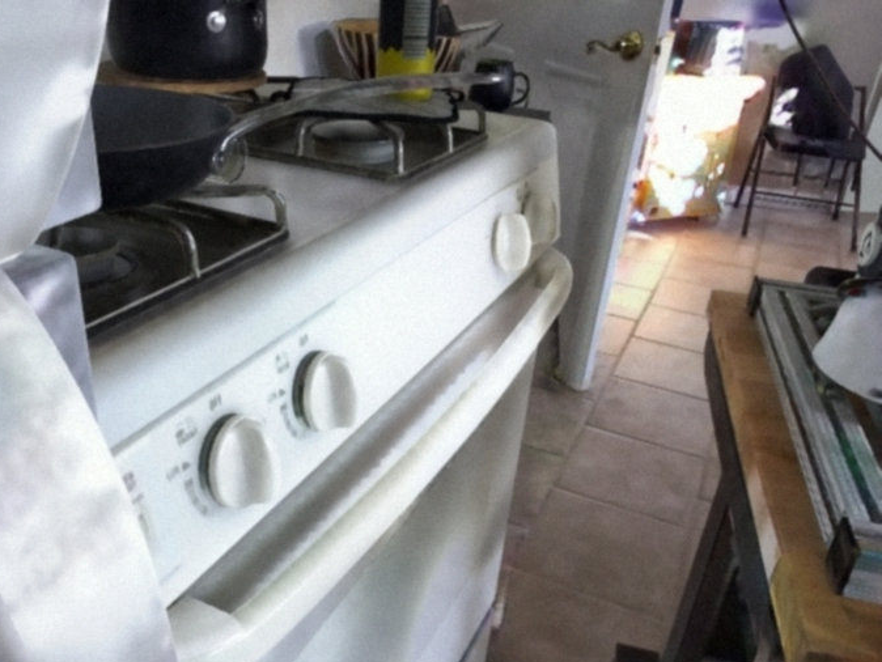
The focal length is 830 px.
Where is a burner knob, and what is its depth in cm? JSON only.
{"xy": [325, 378], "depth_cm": 50.7}
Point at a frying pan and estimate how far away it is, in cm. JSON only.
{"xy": [131, 151], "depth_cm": 44.5}
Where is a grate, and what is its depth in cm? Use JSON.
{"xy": [193, 267], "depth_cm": 49.2}
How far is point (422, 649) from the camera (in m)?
0.927
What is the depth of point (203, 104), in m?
0.580
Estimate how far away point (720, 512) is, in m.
0.816
